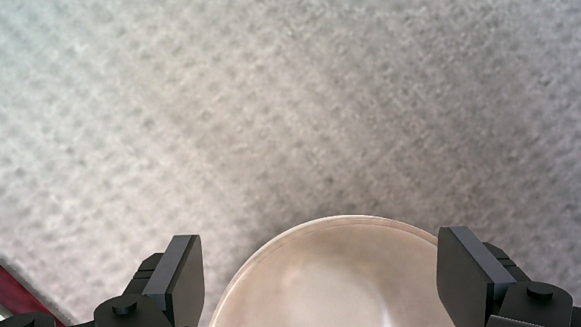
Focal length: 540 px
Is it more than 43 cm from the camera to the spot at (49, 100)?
nope
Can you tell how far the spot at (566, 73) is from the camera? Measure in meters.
0.270 m
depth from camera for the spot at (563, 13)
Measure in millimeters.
269 mm
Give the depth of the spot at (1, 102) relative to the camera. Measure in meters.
0.248 m
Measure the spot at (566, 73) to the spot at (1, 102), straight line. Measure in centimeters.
27.2 cm
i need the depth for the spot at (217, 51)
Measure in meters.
0.255 m
